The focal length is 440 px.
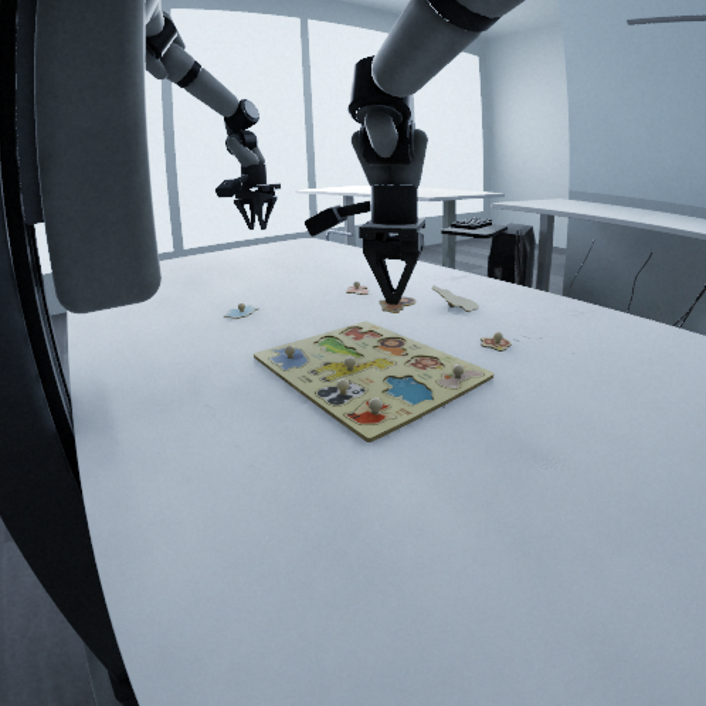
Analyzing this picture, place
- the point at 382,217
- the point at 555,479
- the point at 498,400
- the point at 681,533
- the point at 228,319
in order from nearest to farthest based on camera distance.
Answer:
1. the point at 681,533
2. the point at 555,479
3. the point at 498,400
4. the point at 382,217
5. the point at 228,319

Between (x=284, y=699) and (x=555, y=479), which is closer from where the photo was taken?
(x=284, y=699)

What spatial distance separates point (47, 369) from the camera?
326 mm

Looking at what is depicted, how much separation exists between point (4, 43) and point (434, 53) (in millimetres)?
357

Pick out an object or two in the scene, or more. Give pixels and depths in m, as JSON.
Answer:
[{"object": "animal puzzle board", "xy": [365, 345], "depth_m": 0.542}]

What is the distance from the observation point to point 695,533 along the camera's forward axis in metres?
0.225

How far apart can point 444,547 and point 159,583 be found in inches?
6.91

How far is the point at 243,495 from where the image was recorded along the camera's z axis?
11.95 inches

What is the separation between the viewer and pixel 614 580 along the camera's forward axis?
0.211 metres

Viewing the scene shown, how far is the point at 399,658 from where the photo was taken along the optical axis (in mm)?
186

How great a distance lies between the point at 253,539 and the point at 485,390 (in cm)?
27.8

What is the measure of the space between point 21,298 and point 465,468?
39.3cm

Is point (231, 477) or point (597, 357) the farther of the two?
point (597, 357)

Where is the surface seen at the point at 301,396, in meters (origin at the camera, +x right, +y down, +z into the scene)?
(-0.052, 0.044, 0.440)

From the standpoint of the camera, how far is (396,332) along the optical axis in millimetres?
594

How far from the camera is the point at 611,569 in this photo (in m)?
0.219

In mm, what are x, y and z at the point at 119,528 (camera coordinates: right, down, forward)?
(-158, 128, 259)

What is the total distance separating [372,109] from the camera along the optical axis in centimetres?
36.9
